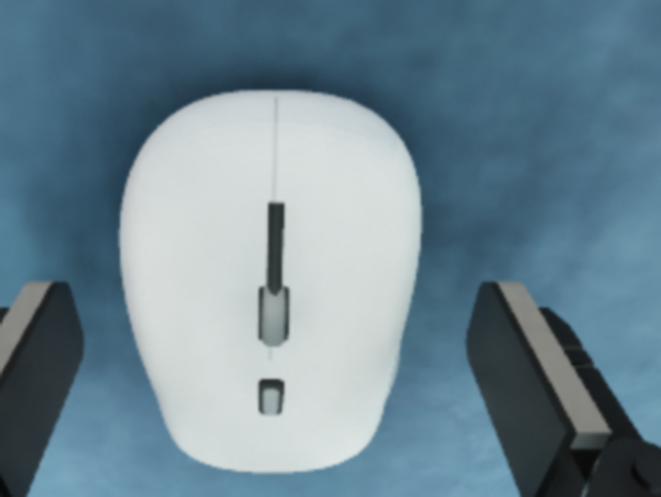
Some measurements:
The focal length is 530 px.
A gripper closing on the white computer mouse needs an opening of about 54 mm.
